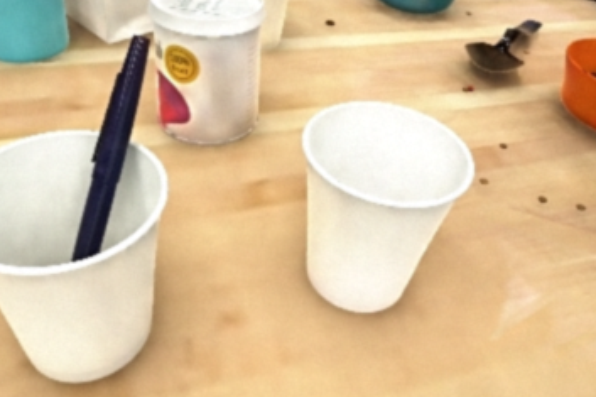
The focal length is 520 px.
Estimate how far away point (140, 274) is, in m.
0.204
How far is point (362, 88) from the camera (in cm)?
46.4
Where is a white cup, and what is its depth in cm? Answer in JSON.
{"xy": [389, 174], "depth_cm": 28.8}
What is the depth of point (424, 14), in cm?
61.8
